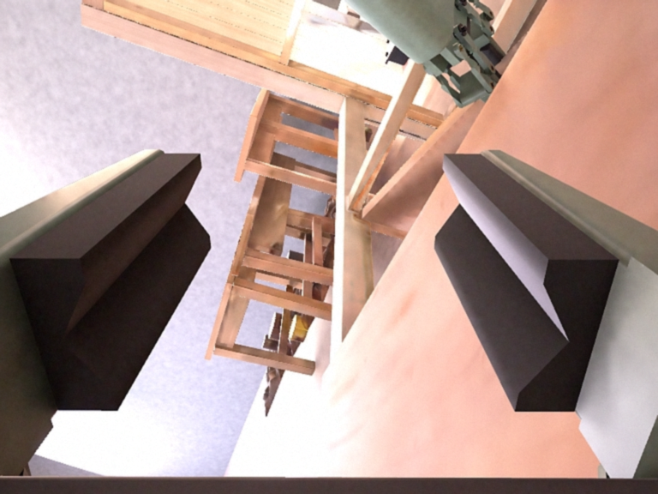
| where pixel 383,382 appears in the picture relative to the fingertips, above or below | below |
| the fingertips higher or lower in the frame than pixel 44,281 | higher |
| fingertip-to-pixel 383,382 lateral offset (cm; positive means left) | -4.0 |
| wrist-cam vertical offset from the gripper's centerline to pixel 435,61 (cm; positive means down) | -1.6 |
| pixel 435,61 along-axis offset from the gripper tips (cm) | 30.5 |
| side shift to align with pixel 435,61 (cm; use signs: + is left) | -8.7 |
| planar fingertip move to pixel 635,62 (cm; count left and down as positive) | [-11.9, -2.4] |
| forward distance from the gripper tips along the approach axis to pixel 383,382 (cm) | 16.2 |
